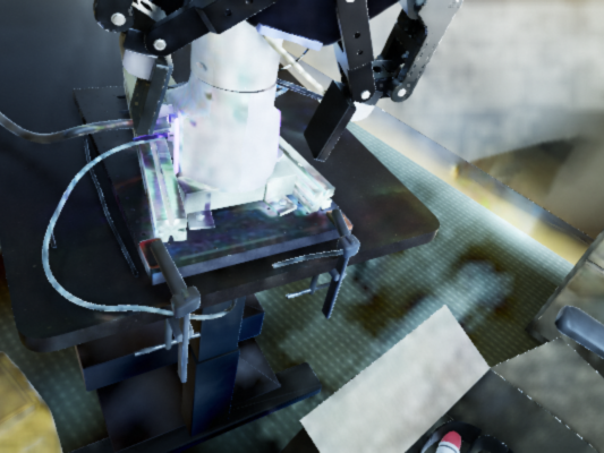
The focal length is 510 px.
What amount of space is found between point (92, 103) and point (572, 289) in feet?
4.58

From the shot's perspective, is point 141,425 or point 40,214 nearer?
point 40,214

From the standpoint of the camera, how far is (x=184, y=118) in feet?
2.12

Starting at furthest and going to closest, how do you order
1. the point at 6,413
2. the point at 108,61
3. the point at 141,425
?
the point at 141,425 > the point at 108,61 > the point at 6,413

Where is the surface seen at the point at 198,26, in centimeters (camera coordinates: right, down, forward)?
(-4.0, -7.7, 19.5)

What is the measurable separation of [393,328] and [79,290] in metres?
1.18

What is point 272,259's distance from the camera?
2.234ft

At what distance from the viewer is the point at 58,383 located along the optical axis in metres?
1.27

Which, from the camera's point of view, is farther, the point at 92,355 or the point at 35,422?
the point at 92,355

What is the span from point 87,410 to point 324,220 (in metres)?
0.88

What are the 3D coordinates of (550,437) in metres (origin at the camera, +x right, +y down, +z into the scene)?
(0.377, 0.321, 0.763)

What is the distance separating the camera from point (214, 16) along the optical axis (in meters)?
0.19

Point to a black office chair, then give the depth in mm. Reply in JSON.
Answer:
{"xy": [587, 333], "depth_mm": 722}

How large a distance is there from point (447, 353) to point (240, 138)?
1.445 ft

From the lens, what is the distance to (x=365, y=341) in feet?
5.08

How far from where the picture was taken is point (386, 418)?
26.58 inches

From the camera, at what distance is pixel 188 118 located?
64.6 cm

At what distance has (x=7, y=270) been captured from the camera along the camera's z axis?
23.23 inches
